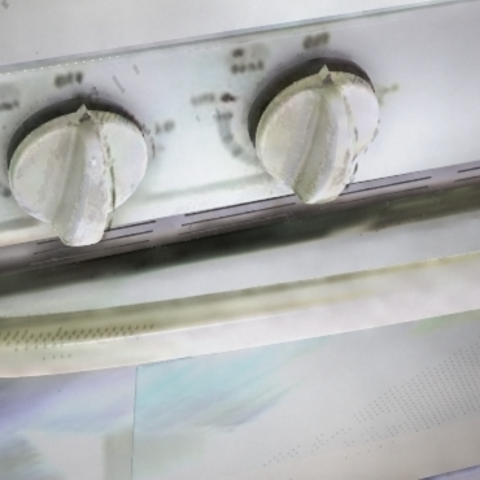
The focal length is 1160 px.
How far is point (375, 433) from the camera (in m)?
0.838
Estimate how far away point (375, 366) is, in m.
0.701
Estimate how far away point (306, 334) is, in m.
0.482
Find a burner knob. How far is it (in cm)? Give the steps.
Pixel: (322, 94)
Opposite edges: (272, 176), (361, 68)
Size in pixels = √((361 - 272)² + (176 - 68)²) = 140 px
Physical size ≈ 5.3 cm
Distance from the camera = focal length · physical size / size in pixels = 1160 · 5.3 / 140 = 43.9 cm
